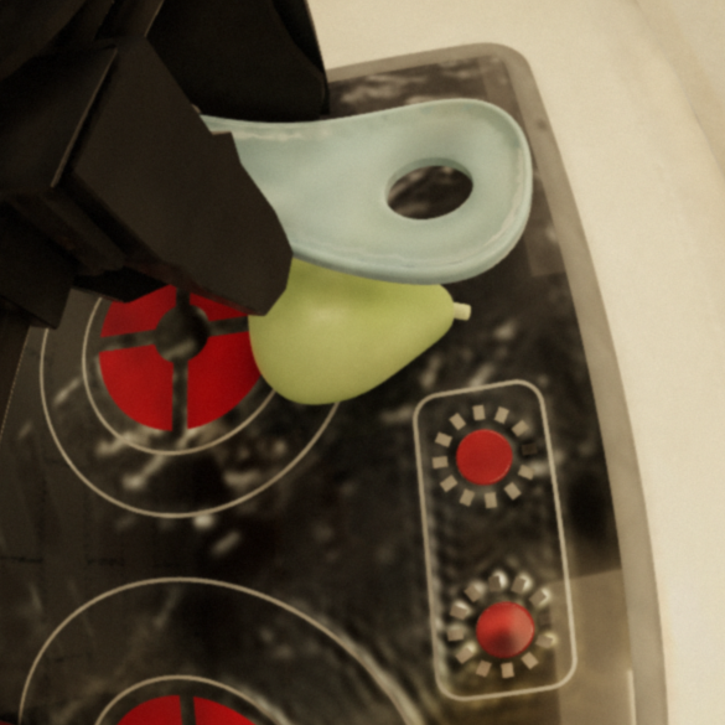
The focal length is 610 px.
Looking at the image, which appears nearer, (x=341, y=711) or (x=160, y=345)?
(x=341, y=711)

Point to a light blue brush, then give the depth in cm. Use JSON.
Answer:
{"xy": [303, 162], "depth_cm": 9.0}

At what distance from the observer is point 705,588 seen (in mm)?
113

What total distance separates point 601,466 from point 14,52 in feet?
0.41

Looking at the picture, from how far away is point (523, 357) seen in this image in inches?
5.19

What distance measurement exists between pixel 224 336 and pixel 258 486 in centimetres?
3.8

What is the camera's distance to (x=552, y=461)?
12.4cm

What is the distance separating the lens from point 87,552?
136mm

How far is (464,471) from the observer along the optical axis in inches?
4.92

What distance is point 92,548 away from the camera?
0.14 meters

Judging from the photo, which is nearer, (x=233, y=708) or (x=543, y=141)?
(x=233, y=708)

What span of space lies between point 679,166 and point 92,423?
0.17 meters

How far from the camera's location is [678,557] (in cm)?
11.6

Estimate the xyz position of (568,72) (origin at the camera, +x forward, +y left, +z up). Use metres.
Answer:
(0.158, -0.061, 0.084)

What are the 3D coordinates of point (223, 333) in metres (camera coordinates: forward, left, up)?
(0.147, 0.034, 0.007)

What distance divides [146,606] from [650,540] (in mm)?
113

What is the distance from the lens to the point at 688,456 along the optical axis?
0.12m
